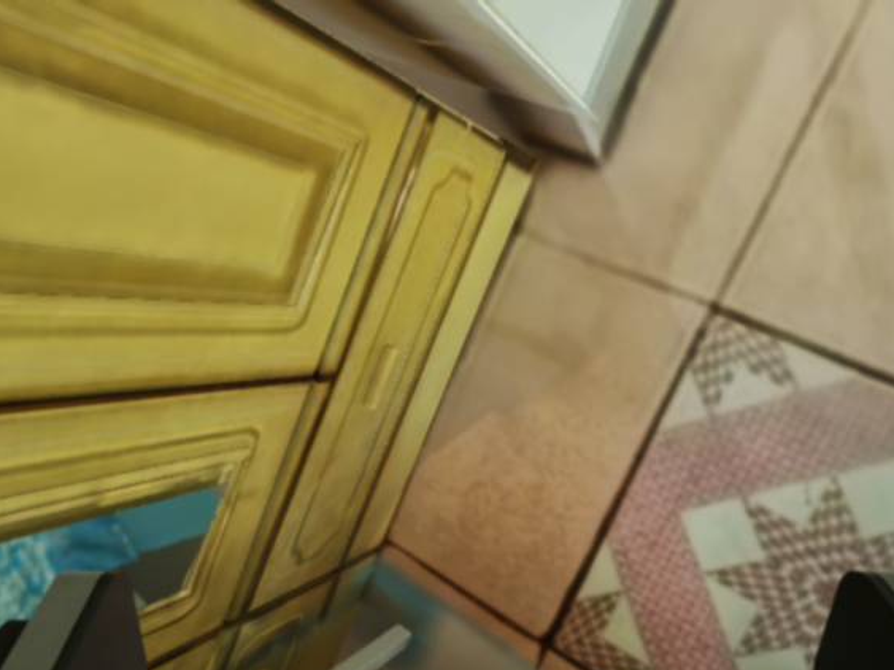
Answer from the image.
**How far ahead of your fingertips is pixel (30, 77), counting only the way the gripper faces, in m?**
About 0.340 m along the axis.

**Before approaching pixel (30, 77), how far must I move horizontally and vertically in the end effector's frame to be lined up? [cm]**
It's 20.4 cm left and 3.0 cm up in the gripper's frame.

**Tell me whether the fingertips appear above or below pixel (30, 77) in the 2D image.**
The fingertips appear below pixel (30, 77) in the 2D image.

